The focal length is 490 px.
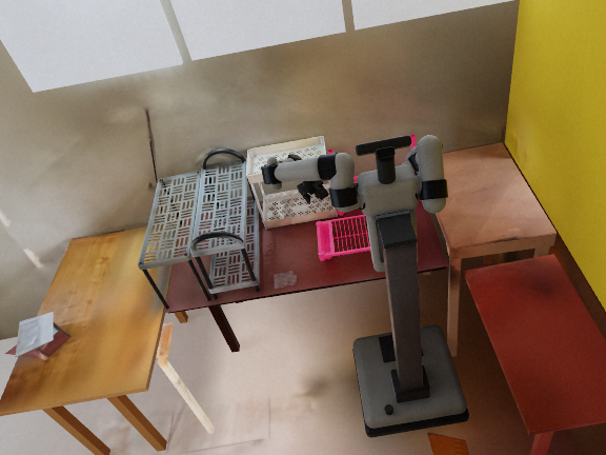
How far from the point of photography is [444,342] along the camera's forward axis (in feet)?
8.012

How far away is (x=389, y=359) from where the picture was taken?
242.2cm

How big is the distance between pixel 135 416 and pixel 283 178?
4.498 ft

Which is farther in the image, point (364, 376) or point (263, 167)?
point (364, 376)

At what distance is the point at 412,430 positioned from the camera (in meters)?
2.285

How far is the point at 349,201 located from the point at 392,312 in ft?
1.573

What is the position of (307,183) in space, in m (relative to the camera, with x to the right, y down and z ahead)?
(0.021, -0.188, 2.121)

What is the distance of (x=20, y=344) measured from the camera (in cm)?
215.1

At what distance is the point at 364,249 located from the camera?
85.32 inches

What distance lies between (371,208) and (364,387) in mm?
1084

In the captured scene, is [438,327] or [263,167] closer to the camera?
[263,167]

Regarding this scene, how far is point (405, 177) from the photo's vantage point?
1.616 meters

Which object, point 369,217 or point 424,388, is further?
point 424,388

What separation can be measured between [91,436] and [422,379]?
5.302ft

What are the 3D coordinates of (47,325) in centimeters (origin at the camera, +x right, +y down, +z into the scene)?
(-109.7, 42.3, 218.4)

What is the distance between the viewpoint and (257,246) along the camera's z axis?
230.0 cm

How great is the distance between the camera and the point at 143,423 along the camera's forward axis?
2355 millimetres

